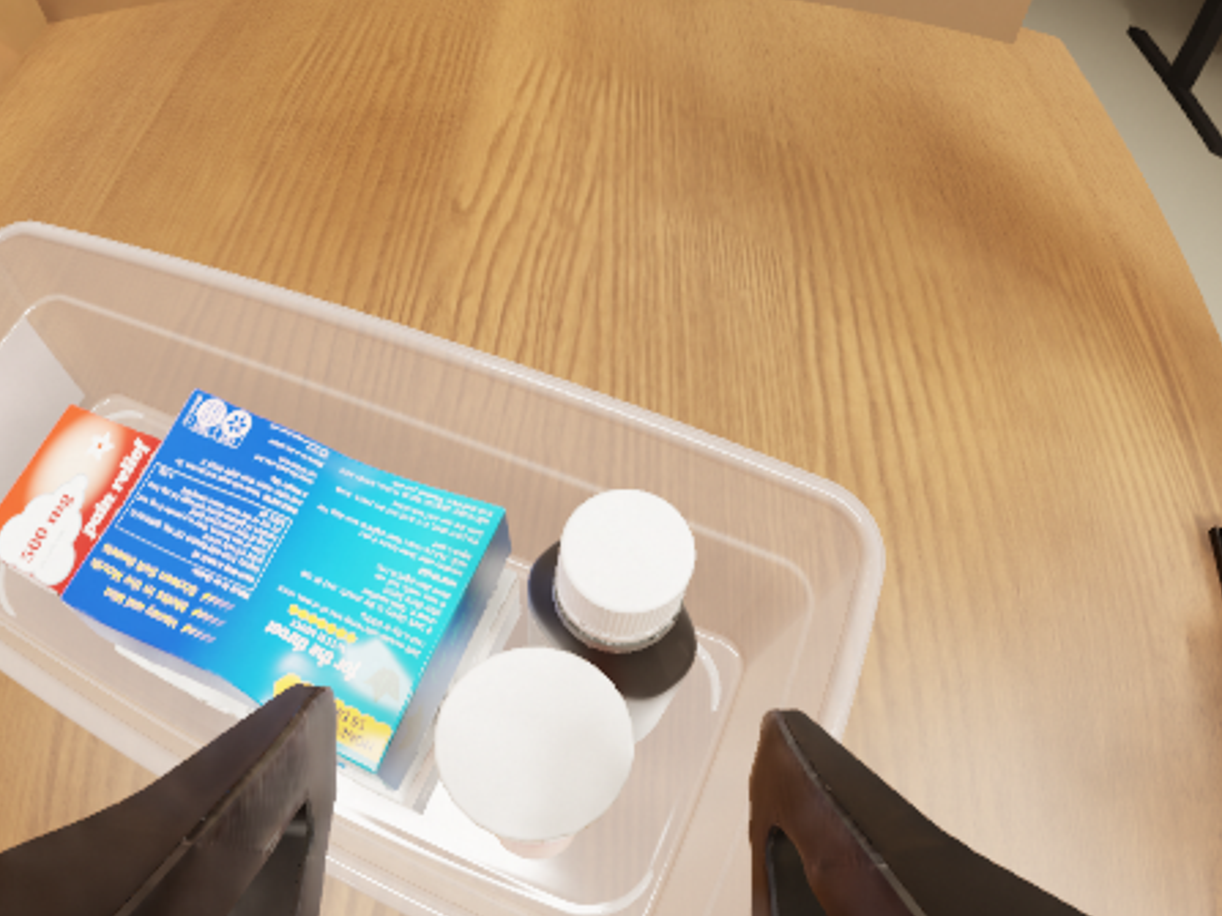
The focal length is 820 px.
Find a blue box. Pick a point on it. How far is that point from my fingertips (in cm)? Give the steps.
Where the fingertips would meet: pixel (545, 740), depth ≈ 9.9 cm
Blue box: pixel (395, 600), depth ≈ 21.3 cm
Ahead = object depth - fingertip depth = 21.3 - 9.9 = 11.4 cm
Right of the fingertips ≈ -3.6 cm
Down from the fingertips ≈ -0.3 cm
Distance = sqrt(ahead^2 + right^2 + down^2) = sqrt(11.4^2 + (-3.6)^2 + (-0.3)^2) = 12.0 cm
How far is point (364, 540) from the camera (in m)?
0.222
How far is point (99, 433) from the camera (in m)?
0.289
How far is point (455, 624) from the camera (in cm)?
21.7
